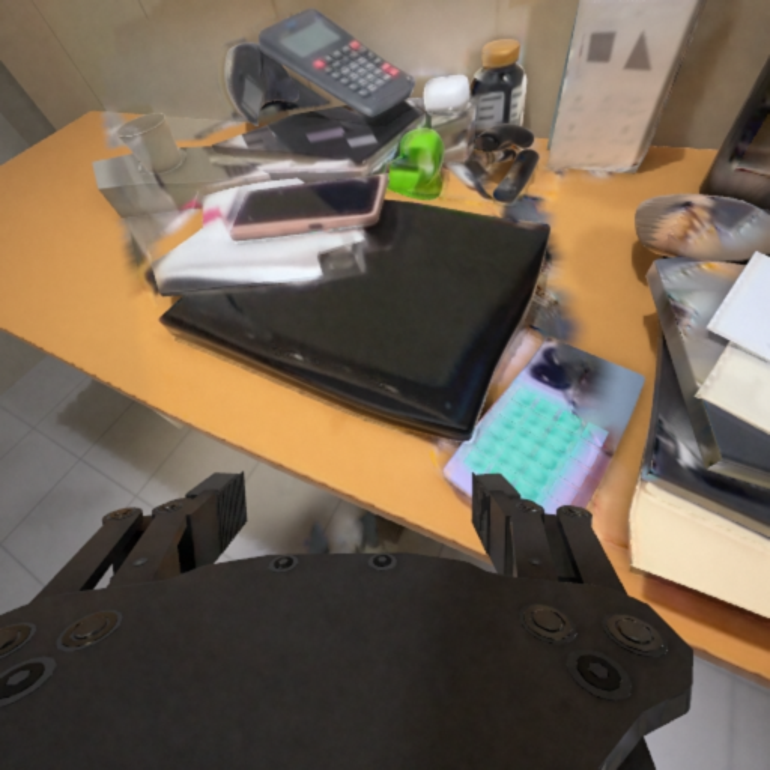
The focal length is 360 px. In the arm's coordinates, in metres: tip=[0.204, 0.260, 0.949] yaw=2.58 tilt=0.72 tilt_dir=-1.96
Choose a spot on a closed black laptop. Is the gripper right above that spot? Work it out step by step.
Closed black laptop: at (376, 315)
Where the gripper would land: (438, 606)
Error right in the picture ≈ -0.016 m
Error up in the picture ≈ 0.190 m
Picture right, in the arm's axes = (cos(yaw), sin(yaw)) = (cos(2.58), sin(2.58)) = (-0.846, 0.533)
Picture up, in the arm's axes = (-sin(yaw), cos(yaw)) = (-0.533, -0.846)
Move = error right * picture right + error up * picture up = -0.016 * (-0.846, 0.533) + 0.190 * (-0.533, -0.846) = (-0.088, -0.169) m
Goal = tip + move = (0.204, 0.260) + (-0.088, -0.169) = (0.116, 0.091) m
Length of the move = sqrt((-0.088)^2 + (-0.169)^2) = 0.191 m
Lined up (within 0.02 m)? 0.191 >= 0.02, so no
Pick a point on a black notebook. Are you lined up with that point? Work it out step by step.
Black notebook: at (740, 454)
Where the gripper would land: (438, 606)
Error right in the picture ≈ 0.183 m
Error up in the picture ≈ 0.037 m
Picture right, in the arm's axes = (cos(yaw), sin(yaw)) = (cos(2.58), sin(2.58)) = (-0.846, 0.533)
Picture up, in the arm's axes = (-sin(yaw), cos(yaw)) = (-0.533, -0.846)
Move = error right * picture right + error up * picture up = 0.183 * (-0.846, 0.533) + 0.037 * (-0.533, -0.846) = (-0.175, 0.066) m
Goal = tip + move = (0.204, 0.260) + (-0.175, 0.066) = (0.029, 0.326) m
Length of the move = sqrt((-0.175)^2 + 0.066^2) = 0.187 m
Lined up (within 0.02 m)? 0.187 >= 0.02, so no
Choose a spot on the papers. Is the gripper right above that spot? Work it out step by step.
Papers: at (190, 268)
Where the gripper would land: (438, 606)
Error right in the picture ≈ -0.217 m
Error up in the picture ≈ 0.283 m
Picture right, in the arm's axes = (cos(yaw), sin(yaw)) = (cos(2.58), sin(2.58)) = (-0.846, 0.533)
Picture up, in the arm's axes = (-sin(yaw), cos(yaw)) = (-0.533, -0.846)
Move = error right * picture right + error up * picture up = -0.217 * (-0.846, 0.533) + 0.283 * (-0.533, -0.846) = (0.033, -0.355) m
Goal = tip + move = (0.204, 0.260) + (0.033, -0.355) = (0.237, -0.095) m
Length of the move = sqrt(0.033^2 + (-0.355)^2) = 0.357 m
Lined up (within 0.02 m)? 0.357 >= 0.02, so no
